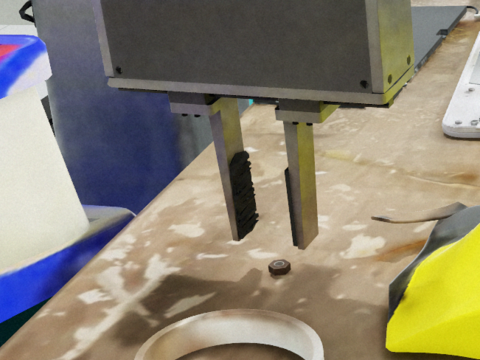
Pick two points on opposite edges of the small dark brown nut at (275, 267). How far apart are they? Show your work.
Real size ≈ 1.3 cm
Opposite edges: (268, 268), (290, 266)
Size in the image = √((290 - 268)² + (268 - 266)²) = 22 px
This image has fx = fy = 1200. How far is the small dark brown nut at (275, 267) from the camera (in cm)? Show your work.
Distance = focal length · real size / size in the image = 1200 · 1.3 / 22 = 70.9 cm
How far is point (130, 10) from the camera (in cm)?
63.5
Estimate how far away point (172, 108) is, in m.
0.656
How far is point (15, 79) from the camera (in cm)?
74.6
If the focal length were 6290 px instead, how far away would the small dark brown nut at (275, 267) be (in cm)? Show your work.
Distance = focal length · real size / size in the image = 6290 · 1.3 / 22 = 371.7 cm
